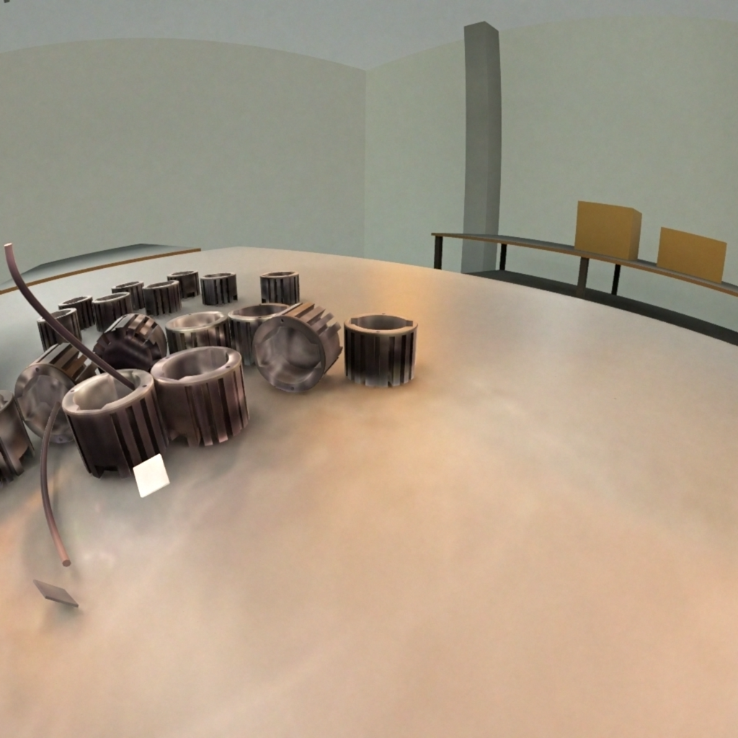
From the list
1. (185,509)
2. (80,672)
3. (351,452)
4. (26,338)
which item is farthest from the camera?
(26,338)

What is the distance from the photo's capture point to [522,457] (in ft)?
0.571

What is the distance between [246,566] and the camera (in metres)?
0.114

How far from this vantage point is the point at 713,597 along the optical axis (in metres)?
0.079

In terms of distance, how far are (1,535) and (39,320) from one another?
305 mm

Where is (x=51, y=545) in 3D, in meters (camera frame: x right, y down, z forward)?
(-0.130, 0.072, 0.103)

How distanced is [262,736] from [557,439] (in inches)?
7.47

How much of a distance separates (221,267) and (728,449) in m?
0.956

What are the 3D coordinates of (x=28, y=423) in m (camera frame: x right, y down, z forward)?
(-0.200, 0.032, 0.155)

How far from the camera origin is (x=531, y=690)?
0.070 meters

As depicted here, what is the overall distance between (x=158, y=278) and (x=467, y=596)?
855 millimetres

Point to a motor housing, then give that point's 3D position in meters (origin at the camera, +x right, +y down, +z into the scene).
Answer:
(104, 411), at (-0.115, 0.019, 0.135)

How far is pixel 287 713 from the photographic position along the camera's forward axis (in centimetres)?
6.7

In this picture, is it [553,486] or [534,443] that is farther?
[534,443]

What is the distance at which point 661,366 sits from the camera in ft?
0.944

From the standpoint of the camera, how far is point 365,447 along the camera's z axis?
0.605ft

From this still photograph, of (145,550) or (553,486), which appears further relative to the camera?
(553,486)

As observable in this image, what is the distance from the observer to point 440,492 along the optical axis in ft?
0.501
